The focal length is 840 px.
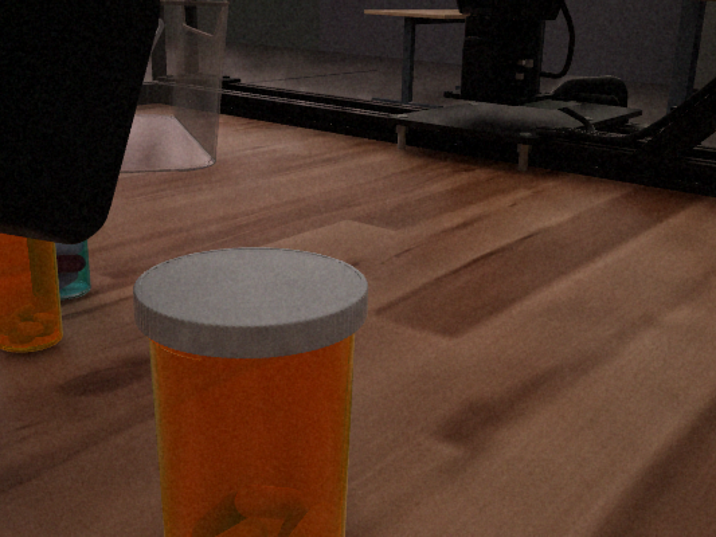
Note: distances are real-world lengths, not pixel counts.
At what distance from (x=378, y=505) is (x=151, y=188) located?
34.8 cm

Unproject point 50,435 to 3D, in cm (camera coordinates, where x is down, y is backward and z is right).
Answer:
(4.7, -23.9, -8.6)

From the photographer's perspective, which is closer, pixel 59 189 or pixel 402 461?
pixel 59 189

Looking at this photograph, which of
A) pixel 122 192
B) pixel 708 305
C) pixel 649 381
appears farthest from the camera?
pixel 122 192

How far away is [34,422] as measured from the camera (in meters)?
0.25

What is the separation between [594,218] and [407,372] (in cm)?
23.8

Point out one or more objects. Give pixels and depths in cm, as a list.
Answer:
- small orange medicine bottle (28, 269): 28.0 cm

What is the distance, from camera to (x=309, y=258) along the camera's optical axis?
0.18 meters

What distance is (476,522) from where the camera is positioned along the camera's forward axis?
205 millimetres

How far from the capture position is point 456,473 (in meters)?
0.23

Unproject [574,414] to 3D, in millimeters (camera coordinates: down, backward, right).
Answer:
(45, -258, 67)

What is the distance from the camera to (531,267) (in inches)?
15.41

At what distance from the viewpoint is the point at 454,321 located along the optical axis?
1.072ft

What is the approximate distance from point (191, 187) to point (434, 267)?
19.8 centimetres

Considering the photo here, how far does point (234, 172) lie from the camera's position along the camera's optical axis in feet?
1.85

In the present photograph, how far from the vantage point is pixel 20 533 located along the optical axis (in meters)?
0.20

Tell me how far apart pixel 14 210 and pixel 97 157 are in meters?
0.02

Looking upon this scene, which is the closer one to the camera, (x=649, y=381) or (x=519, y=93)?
(x=649, y=381)
